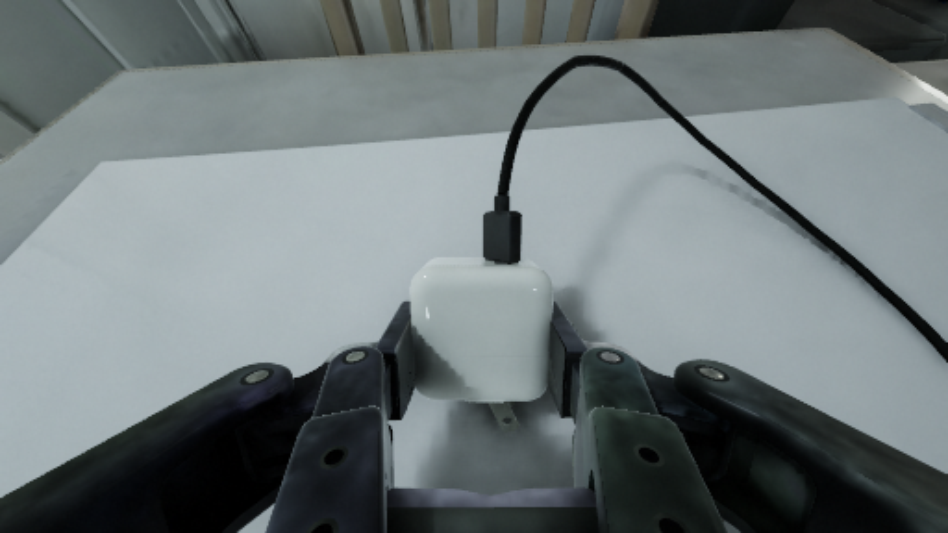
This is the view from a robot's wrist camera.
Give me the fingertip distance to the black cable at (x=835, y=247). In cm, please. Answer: 17.9cm
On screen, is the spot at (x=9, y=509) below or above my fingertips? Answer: below
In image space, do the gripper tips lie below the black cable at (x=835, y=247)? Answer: yes
